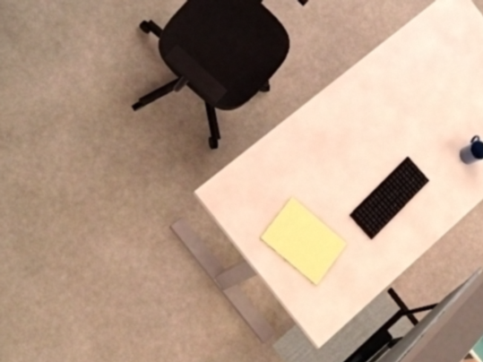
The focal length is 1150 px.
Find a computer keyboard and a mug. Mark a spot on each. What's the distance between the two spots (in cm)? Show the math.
Computer keyboard: pixel (391, 196), depth ≈ 449.6 cm
Mug: pixel (479, 151), depth ≈ 464.0 cm
Offset across the image ≈ 41.6 cm
Depth offset = 464.0 - 449.6 = 14.4 cm
Distance = √(offset across the image² + depth offset²) = √(41.6² + 14.4²) = 44.0 cm
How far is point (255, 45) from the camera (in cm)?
470.5
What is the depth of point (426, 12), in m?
4.731
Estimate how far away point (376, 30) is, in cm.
546.9
